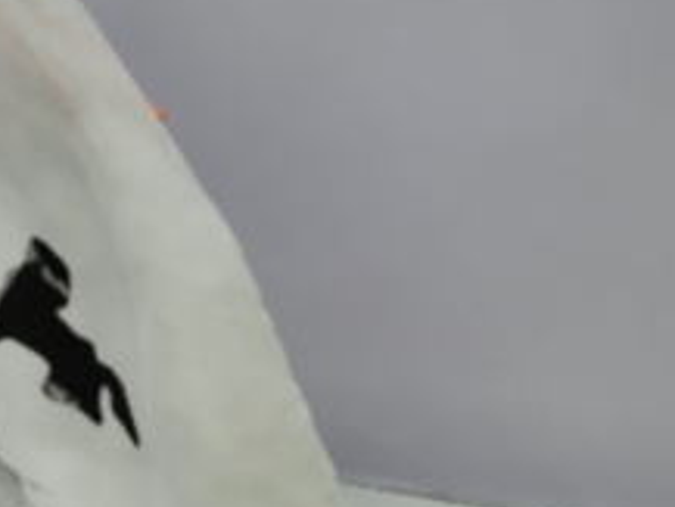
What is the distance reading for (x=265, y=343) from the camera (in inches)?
21.15

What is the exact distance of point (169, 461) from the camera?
1.886 feet

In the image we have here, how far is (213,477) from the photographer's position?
564 mm

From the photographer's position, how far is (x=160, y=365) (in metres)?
0.539

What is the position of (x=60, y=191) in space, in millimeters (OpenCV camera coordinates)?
(-136, -31, 593)

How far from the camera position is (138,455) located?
68.0 centimetres

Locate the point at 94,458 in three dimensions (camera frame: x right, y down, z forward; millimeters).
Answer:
(-141, 119, 694)

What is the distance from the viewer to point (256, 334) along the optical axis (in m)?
0.534

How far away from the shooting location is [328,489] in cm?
57.3

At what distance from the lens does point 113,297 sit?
61.8cm

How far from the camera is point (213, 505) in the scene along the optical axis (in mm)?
580
